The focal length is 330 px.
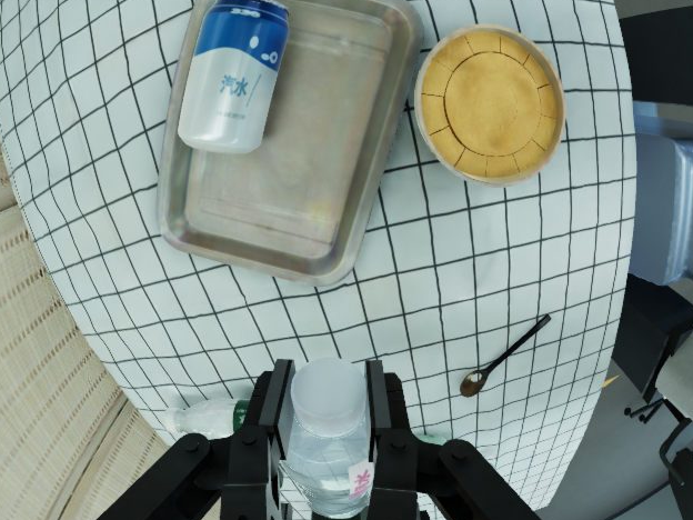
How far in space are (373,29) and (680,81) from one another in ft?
1.45

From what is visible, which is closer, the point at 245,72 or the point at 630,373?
the point at 245,72

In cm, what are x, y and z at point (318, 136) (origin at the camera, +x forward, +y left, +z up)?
(25.0, 2.2, 9.8)

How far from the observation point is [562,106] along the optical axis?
189 millimetres

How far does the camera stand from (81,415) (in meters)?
0.43

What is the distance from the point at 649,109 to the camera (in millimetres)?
592

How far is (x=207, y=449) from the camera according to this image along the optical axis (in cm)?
8.5

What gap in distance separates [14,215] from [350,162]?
1.457ft

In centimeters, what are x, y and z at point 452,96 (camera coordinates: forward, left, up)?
(19.9, -7.2, 11.1)

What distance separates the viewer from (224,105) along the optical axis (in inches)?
7.22

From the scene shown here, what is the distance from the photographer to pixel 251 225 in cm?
28.0

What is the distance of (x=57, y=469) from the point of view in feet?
1.09

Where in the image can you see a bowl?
[526,42]

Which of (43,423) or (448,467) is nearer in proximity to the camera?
(448,467)

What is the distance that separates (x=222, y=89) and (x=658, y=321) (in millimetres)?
689

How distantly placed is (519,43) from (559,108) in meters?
0.06

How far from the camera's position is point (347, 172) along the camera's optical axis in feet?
0.86

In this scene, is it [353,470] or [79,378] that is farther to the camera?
[79,378]
